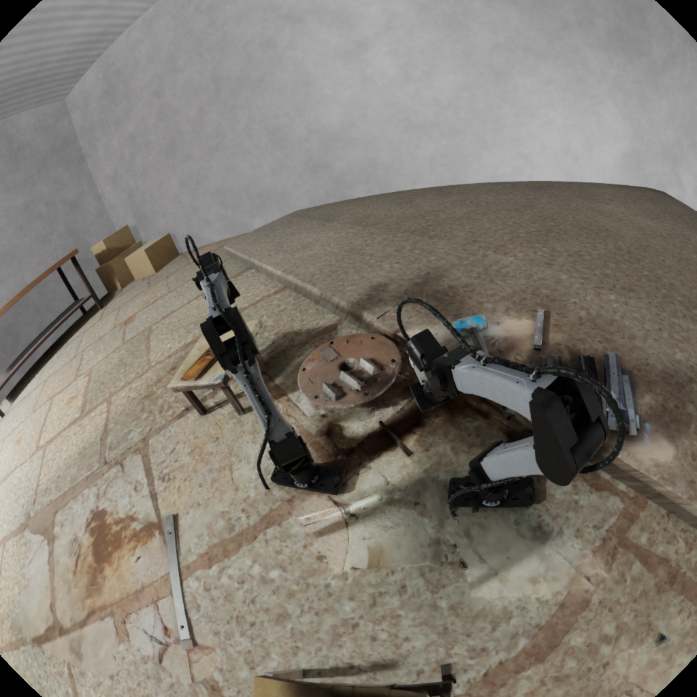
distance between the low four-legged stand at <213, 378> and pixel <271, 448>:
37.5 cm.
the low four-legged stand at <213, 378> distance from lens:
94.0 cm.
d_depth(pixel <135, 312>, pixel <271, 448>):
167.4 cm.
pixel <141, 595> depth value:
56.4 cm.
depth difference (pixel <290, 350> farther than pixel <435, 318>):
24.8 cm.
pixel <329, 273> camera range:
150.7 cm.
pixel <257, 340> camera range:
140.3 cm.
